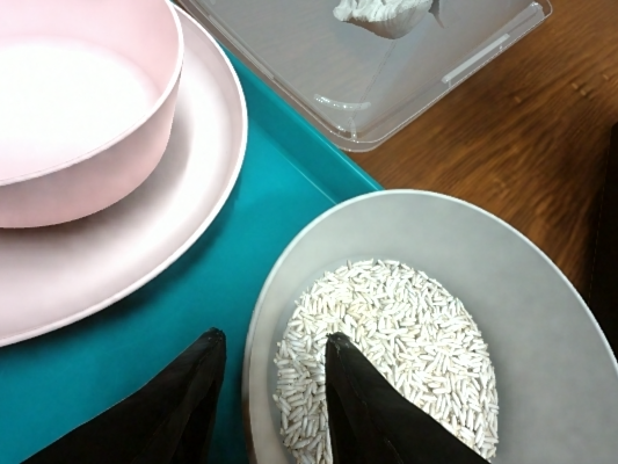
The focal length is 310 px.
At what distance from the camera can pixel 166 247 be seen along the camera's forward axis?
126 mm

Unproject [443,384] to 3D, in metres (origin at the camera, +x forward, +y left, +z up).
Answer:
(0.120, -0.050, -0.057)

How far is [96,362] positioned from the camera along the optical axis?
108mm

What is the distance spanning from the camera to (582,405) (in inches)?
4.29

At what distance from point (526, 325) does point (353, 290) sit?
2.67 inches

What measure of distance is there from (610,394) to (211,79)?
206 millimetres

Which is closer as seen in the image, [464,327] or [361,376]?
[361,376]

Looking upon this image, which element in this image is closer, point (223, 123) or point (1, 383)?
point (1, 383)

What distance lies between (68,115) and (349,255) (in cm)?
14.0

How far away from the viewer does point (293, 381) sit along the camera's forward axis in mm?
116

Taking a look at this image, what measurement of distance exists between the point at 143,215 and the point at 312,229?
79mm

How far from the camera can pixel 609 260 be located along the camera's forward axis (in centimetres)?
18.5

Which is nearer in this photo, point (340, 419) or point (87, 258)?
point (340, 419)

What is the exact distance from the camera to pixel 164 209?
134 mm

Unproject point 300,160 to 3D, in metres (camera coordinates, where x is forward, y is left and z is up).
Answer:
(0.165, 0.005, 0.037)

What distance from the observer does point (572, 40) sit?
317 mm

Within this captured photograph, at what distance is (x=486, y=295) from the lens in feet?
0.446
